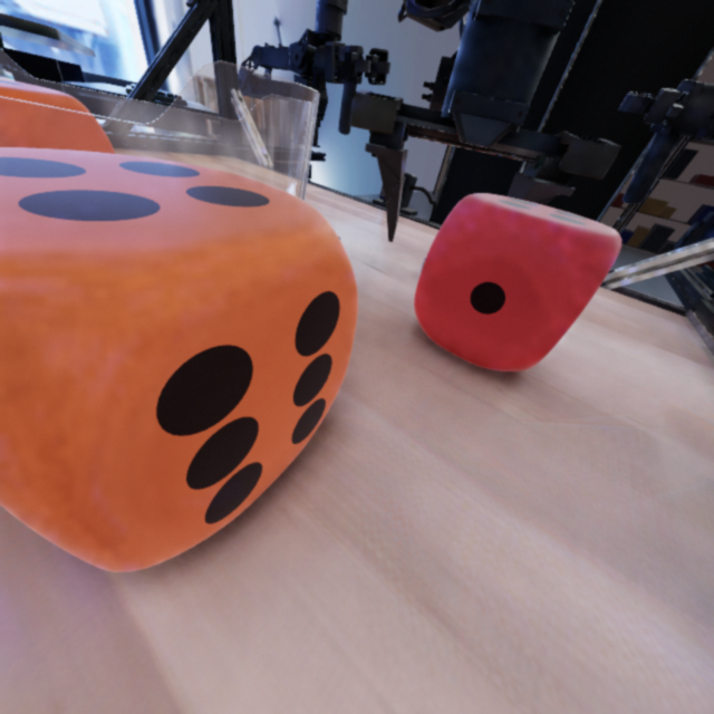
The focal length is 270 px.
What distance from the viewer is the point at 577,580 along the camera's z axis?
88 mm

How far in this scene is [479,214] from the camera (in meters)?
0.130

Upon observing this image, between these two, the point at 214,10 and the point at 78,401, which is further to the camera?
the point at 214,10

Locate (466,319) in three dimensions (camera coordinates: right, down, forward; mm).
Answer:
(61, -21, 153)

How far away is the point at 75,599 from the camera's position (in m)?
0.066

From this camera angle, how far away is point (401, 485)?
10.2cm

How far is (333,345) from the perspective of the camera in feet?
0.255

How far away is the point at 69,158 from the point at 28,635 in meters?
0.107

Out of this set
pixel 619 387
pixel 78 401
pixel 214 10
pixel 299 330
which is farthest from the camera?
pixel 214 10

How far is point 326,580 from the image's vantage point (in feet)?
0.252

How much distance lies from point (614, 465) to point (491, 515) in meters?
0.076

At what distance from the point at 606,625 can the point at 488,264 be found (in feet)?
0.445

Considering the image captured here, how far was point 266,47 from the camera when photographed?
2.384 feet

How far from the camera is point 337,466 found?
0.338ft

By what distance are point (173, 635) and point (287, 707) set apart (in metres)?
0.030

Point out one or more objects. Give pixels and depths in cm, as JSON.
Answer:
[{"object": "big red die", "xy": [524, 264], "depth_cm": 12.5}]

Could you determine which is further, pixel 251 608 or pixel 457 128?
pixel 457 128

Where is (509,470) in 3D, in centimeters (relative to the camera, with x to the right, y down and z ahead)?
(6.4, 4.8, 11.5)
